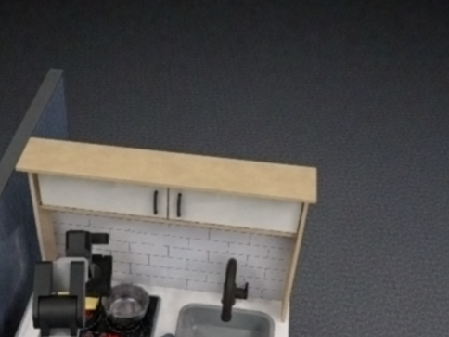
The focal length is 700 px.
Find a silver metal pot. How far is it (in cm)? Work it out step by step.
Pixel: (120, 305)
Endpoints: (111, 321), (140, 286)
Size in the image = √((140 - 111)² + (321 - 286)²) = 45 px
Real size ≈ 11.9 cm
Distance from the camera = focal length × real size / size in the image = 700 × 11.9 / 45 = 185.1 cm
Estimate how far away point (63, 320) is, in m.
1.260
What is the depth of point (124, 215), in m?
1.614
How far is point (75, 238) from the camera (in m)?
1.565
